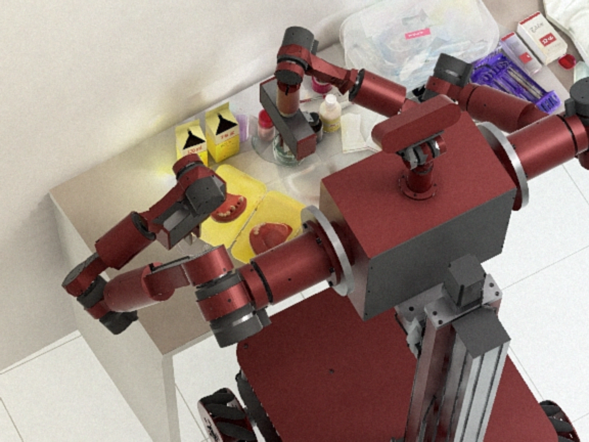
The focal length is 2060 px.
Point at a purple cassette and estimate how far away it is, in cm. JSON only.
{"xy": [477, 77], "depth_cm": 443.0}
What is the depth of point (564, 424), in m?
4.675
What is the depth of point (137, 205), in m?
4.256
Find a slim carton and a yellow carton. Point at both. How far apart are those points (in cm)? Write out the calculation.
Slim carton: pixel (515, 48), depth ≈ 445.0 cm
Yellow carton: pixel (221, 142), depth ≈ 424.6 cm
Difference in the image plane ≈ 65.5 cm
Depth difference = 445.0 - 424.6 = 20.4 cm
Straight-line distance = √(difference in the image plane² + depth difference²) = √(65.5² + 20.4²) = 68.6 cm
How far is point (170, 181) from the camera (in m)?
4.285
